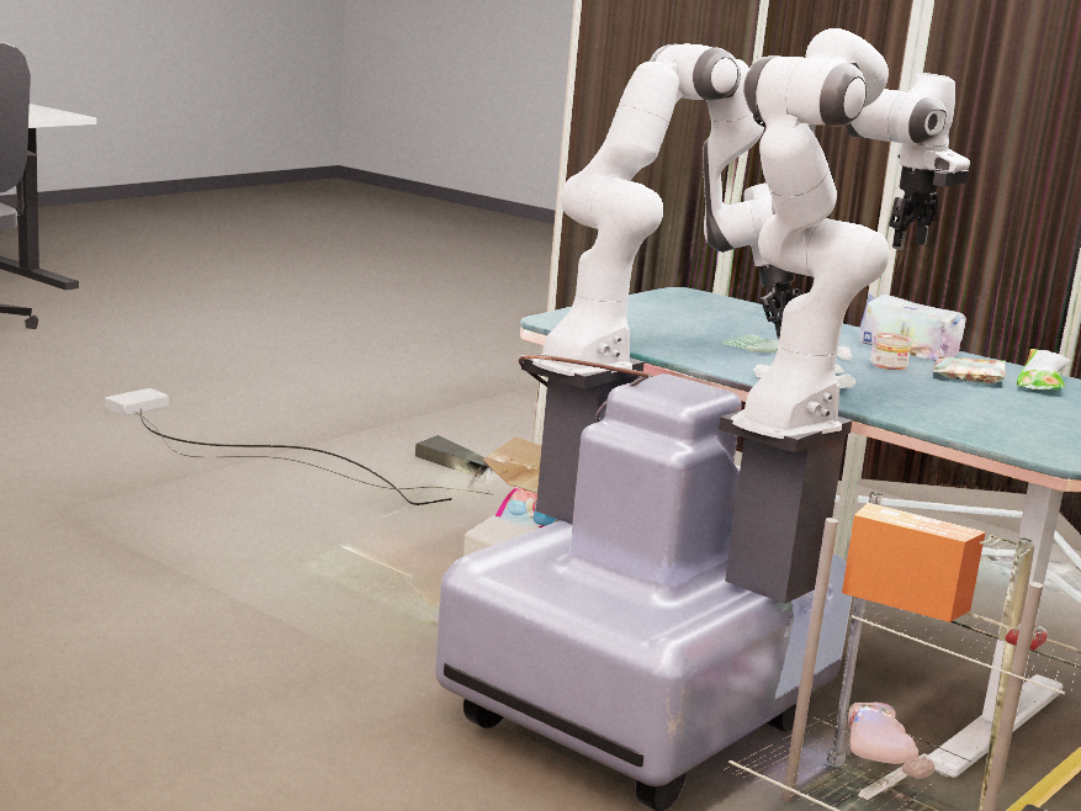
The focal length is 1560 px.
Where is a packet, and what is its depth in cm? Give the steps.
Position in the image: (989, 374)
Endpoints: (933, 367), (1005, 372)
Size in the image = sqrt((1005 - 933)**2 + (372 - 367)**2) = 72 px
Real size ~ 15.5 cm
Distance = focal length * real size / size in the image = 1560 * 15.5 / 72 = 335.8 cm
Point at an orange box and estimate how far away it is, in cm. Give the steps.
Position in the image: (942, 582)
Endpoints: (849, 547), (976, 579)
Size in the image = sqrt((976 - 849)**2 + (579 - 547)**2) = 131 px
Real size ~ 24.0 cm
Distance = focal length * real size / size in the image = 1560 * 24.0 / 131 = 285.8 cm
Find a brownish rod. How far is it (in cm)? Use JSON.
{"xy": [1015, 613], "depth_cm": 292.0}
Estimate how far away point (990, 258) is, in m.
4.02
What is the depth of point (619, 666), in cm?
290.4
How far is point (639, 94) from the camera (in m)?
3.17
